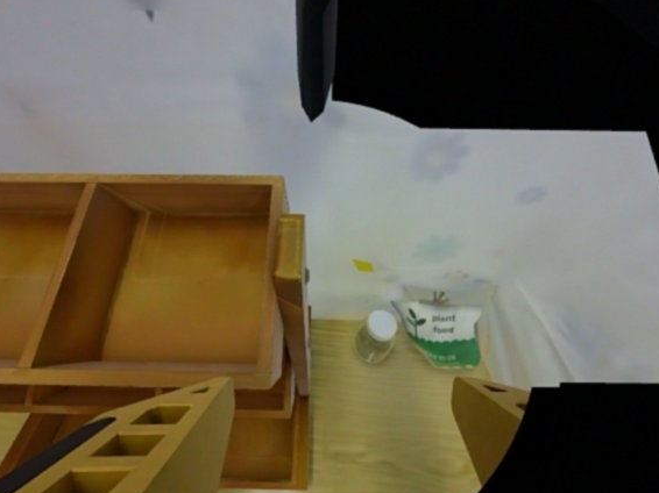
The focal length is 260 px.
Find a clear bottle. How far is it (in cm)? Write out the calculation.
Position in the image: (370, 347)
Edges: (356, 333), (387, 352)
Apparent size = √((387 − 356)² + (352 − 333)²) = 36 px
Physical size ≈ 5.7 cm
Depth = focal length × physical size / apparent size = 260 × 5.7 / 36 = 41.2 cm
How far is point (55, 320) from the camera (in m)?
0.148
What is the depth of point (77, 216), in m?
0.165
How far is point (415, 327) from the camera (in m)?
0.380
